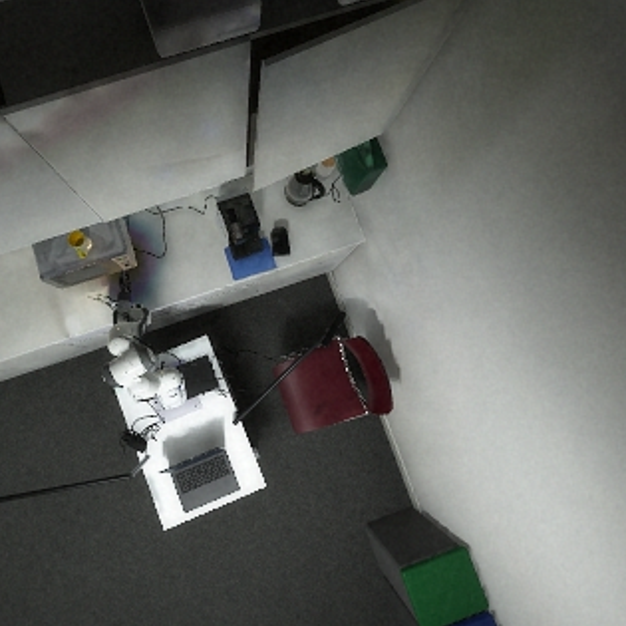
Where along the depth axis is the ajar cupboard door at (x=348, y=100), counting from the camera (m)? Around 1.32 meters.
What's the distance to the laptop at (x=201, y=475) from the camera position (m)? Around 2.17 meters.
Quick one: depth of the surface at (x=64, y=509) (m)? Around 2.67 meters.
Give the depth of the surface at (x=428, y=134) relative to the camera. In m, please. Around 1.54 meters.
